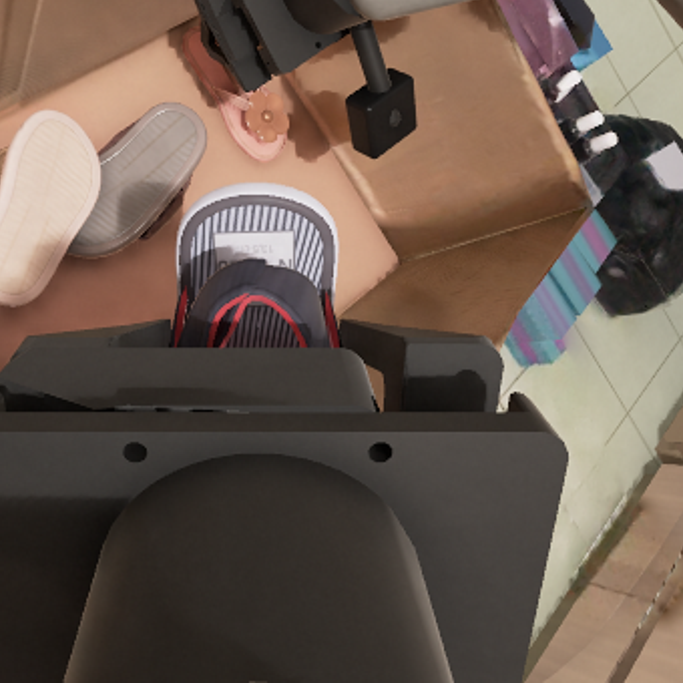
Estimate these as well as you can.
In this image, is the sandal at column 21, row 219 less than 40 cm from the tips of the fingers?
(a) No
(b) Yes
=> b
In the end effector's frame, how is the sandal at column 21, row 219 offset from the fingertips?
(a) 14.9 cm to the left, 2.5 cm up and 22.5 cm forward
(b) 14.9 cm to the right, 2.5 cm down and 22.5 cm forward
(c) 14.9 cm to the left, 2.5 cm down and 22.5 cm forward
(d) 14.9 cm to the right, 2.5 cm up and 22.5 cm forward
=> c
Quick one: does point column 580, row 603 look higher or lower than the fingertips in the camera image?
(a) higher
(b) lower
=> b
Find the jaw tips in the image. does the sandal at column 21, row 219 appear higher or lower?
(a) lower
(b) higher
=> b
